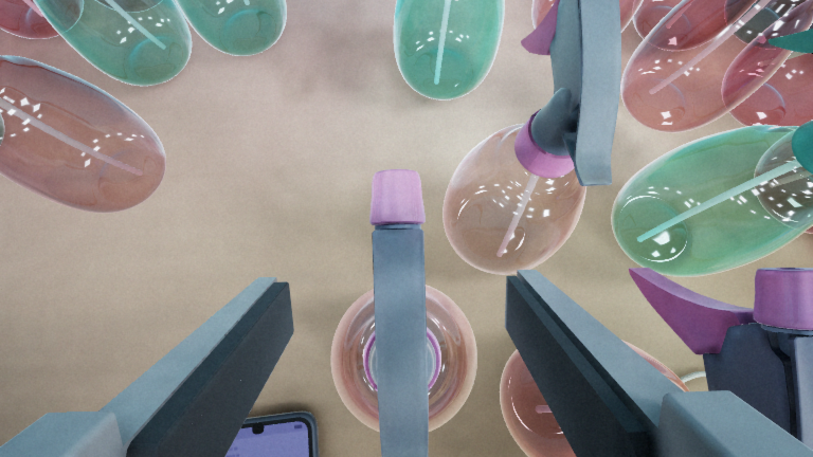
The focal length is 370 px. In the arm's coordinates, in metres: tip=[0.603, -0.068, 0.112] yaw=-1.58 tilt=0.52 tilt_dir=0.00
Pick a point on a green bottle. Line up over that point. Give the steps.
Green bottle: at (701, 221)
Going straight down, the gripper lands at: (399, 309)
Offset right in the picture ≈ 0.171 m
Offset up in the picture ≈ 0.052 m
Picture right, in the arm's axes = (cos(yaw), sin(yaw)) = (cos(-1.58), sin(-1.58)) = (-0.009, -1.000)
Picture up, in the arm's axes = (-sin(yaw), cos(yaw)) = (1.000, -0.009)
Move = offset right × picture right + offset up × picture up = 0.171 × (-0.009, -1.000) + 0.052 × (1.000, -0.009) = (0.050, -0.171) m
New position = tip + move = (0.603, -0.068) + (0.050, -0.171) = (0.653, -0.239) m
Length of the move = √(0.050² + (-0.171)²) = 0.178 m
Lined up already (within 0.02 m)? 0.178 ≥ 0.02, so no
